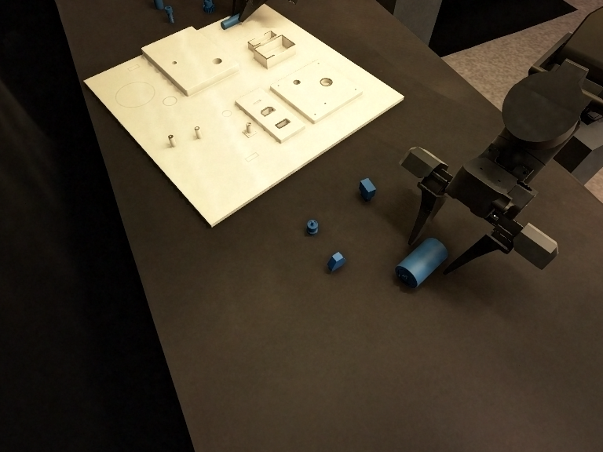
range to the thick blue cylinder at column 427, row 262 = 445 mm.
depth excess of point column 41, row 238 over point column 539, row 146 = 814 mm.
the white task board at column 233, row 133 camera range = 587 mm.
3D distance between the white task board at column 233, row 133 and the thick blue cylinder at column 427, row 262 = 343 mm.
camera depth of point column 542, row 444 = 375 mm.
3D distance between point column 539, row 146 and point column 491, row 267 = 186 mm.
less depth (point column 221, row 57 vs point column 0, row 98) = Point column 221, row 57.
